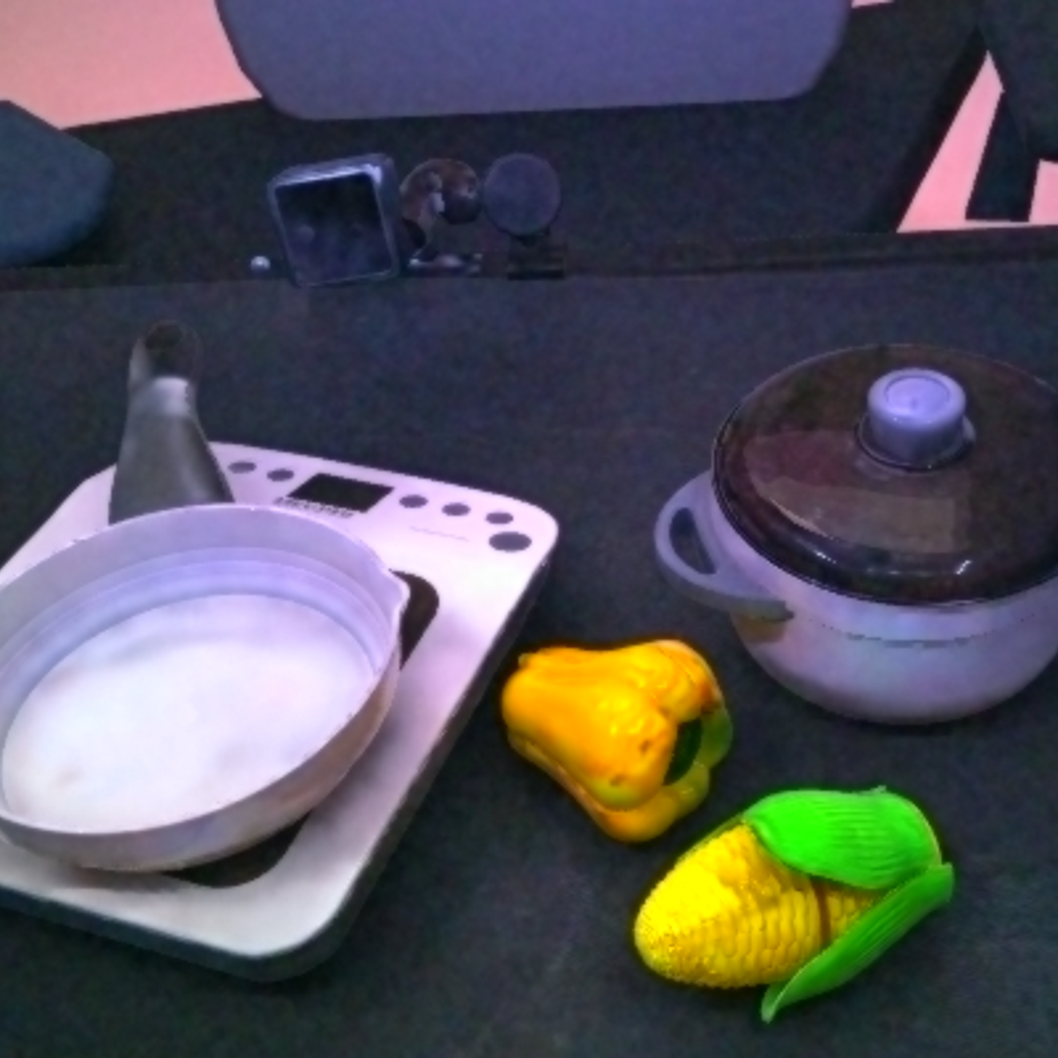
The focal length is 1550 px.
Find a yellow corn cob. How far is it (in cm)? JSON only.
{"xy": [704, 924], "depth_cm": 35.7}
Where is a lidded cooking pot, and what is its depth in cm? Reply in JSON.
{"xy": [789, 646], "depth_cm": 43.5}
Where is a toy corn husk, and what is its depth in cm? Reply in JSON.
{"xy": [895, 847], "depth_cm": 37.2}
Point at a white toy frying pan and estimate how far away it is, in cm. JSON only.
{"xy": [70, 728], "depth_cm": 40.8}
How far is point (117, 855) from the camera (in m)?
0.353
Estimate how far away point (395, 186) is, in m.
0.635
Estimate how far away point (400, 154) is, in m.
1.176
